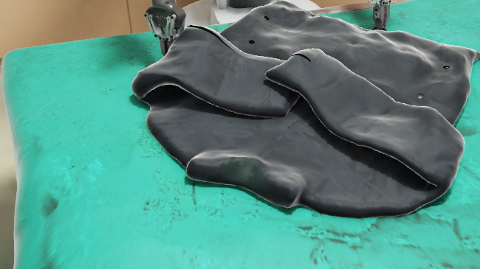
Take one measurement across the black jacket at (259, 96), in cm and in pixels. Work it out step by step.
Actual size ≈ 59.5 cm
Edges: (145, 67), (463, 150)
Size in pixels = sqrt((463 - 145)^2 + (150 - 67)^2) = 329 px
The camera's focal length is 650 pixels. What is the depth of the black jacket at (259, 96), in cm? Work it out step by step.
Distance = focal length * actual size / size in pixels = 650 * 59.5 / 329 = 117.6 cm
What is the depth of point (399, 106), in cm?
120.3
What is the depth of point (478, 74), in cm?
133.8
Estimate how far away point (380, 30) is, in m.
1.426
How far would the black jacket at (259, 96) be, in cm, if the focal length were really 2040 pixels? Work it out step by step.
Distance = focal length * actual size / size in pixels = 2040 * 59.5 / 329 = 368.9 cm
